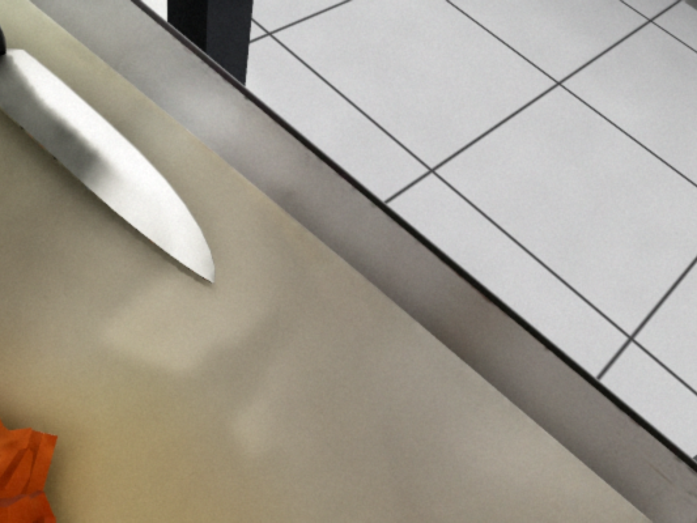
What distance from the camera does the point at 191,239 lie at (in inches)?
7.37

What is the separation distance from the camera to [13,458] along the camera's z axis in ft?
0.47

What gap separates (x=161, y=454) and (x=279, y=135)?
4.85 inches

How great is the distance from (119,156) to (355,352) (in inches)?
3.46

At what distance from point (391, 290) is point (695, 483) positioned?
0.338 feet

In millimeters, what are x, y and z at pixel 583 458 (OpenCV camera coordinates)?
(66, 55, 190)

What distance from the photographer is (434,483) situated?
163 mm

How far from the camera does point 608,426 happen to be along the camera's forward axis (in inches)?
7.76

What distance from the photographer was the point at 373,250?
8.60 inches

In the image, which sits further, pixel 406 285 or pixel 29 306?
pixel 406 285

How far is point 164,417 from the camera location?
0.16 meters

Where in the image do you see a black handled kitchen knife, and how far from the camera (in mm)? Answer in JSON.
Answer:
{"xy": [106, 175], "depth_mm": 193}

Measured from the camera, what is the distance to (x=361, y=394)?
0.568 feet

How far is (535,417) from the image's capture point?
0.19 metres

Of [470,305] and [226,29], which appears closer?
[470,305]

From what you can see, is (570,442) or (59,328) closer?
(59,328)

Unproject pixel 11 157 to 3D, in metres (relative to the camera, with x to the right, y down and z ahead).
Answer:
(-0.095, -0.029, 0.195)

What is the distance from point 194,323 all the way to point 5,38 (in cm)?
12.1
